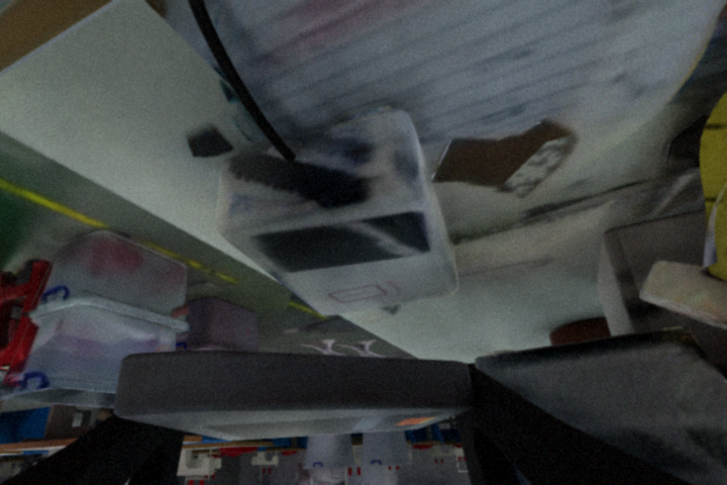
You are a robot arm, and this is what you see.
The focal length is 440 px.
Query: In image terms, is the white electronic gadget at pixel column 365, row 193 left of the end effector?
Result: Nope.
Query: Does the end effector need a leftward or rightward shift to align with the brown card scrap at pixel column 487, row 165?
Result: Right.
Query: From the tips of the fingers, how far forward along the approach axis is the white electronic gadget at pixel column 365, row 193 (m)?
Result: 0.036 metres.
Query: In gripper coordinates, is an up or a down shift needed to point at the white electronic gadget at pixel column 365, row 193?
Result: Up.
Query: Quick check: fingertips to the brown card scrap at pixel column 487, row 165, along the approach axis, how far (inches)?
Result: 3.1 inches.
